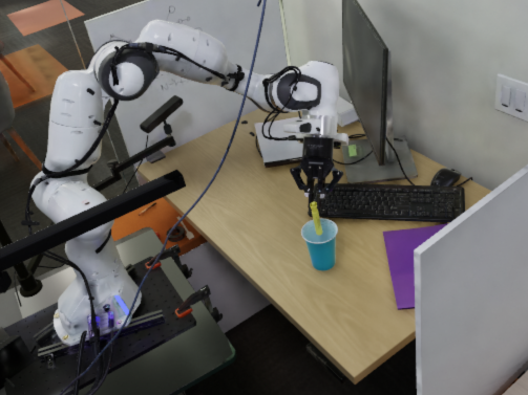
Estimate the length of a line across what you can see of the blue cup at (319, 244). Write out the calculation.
Physical size: about 7.6 cm
Edge pixels: (306, 244), (335, 244)
Size in pixels = 335 - 306 = 29 px
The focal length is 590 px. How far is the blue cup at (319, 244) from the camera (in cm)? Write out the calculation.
Distance = focal length * physical size / size in pixels = 590 * 7.6 / 29 = 154.6 cm
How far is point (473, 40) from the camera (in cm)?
165.3
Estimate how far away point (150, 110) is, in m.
2.110
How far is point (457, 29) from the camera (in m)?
1.686
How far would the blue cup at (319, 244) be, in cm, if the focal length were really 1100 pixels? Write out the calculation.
Distance = focal length * physical size / size in pixels = 1100 * 7.6 / 29 = 288.3 cm
